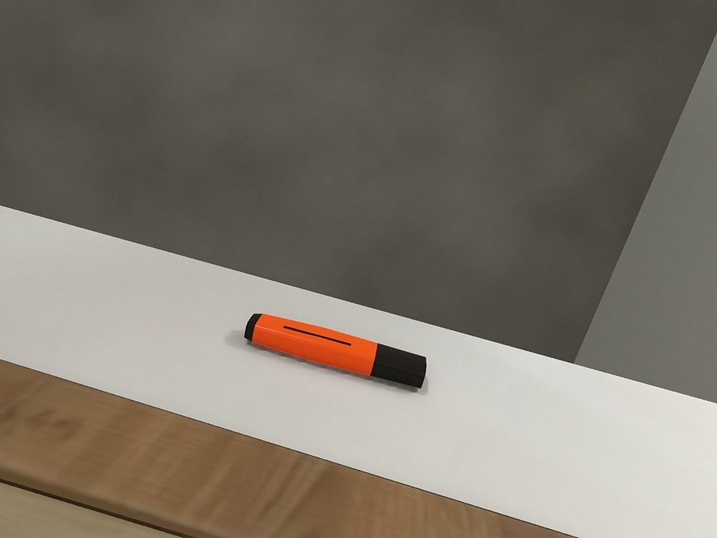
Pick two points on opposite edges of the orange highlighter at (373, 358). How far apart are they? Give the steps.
Real size ≈ 8.2 cm
Endpoints: (298, 339), (425, 372)
Size in the image = sqrt((425 - 298)^2 + (372 - 339)^2) = 131 px
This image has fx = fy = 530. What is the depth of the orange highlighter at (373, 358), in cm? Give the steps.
Distance from the camera = focal length * real size / size in the image = 530 * 8.2 / 131 = 33.2 cm
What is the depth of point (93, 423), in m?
0.241
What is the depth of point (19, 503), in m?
0.195
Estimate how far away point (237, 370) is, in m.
0.312
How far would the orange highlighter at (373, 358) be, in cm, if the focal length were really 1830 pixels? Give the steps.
Distance from the camera = focal length * real size / size in the image = 1830 * 8.2 / 131 = 114.5 cm
